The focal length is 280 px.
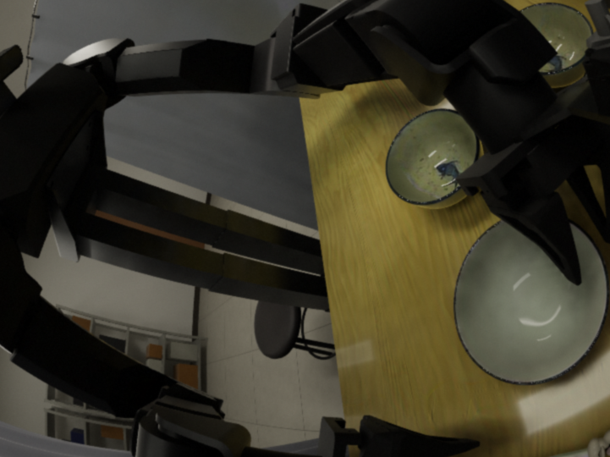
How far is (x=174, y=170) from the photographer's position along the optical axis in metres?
1.017

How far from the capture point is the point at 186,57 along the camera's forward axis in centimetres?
33.2

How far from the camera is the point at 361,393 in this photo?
1.007 feet

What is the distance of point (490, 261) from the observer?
7.94 inches

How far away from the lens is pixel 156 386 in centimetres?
33.5

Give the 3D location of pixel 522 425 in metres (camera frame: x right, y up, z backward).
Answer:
(0.193, -0.179, -0.146)

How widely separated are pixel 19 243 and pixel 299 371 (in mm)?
1581

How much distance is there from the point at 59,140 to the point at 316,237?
1581 mm

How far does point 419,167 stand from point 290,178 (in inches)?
33.92

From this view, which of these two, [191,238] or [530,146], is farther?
[191,238]

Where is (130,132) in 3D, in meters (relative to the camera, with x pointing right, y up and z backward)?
(-0.643, 0.348, -0.830)

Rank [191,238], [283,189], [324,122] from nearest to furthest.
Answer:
[191,238] < [324,122] < [283,189]

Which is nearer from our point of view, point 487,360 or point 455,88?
point 455,88

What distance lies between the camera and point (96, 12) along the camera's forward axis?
455 mm

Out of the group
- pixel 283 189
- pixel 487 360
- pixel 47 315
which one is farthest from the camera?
pixel 283 189

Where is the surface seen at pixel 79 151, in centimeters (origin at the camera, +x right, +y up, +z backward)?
(-33.0, 10.9, -29.6)

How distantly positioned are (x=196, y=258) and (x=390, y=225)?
301mm

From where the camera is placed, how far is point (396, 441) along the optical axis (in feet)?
0.323

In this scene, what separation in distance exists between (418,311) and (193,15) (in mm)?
859

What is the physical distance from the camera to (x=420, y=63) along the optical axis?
10.7 cm

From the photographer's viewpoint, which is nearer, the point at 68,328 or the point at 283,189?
the point at 68,328

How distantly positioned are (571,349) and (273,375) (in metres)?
1.879

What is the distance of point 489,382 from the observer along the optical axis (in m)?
0.191
